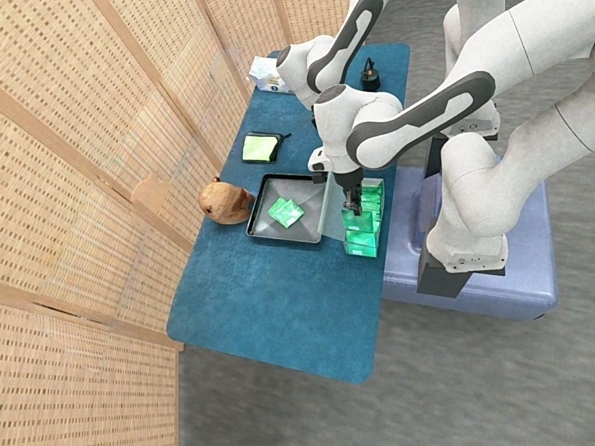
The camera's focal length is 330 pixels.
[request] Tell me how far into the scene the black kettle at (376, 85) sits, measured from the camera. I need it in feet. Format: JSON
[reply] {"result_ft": 5}
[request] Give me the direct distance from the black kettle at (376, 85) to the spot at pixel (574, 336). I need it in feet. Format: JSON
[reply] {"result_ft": 5}
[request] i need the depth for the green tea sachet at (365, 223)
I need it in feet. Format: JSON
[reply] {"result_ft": 3}
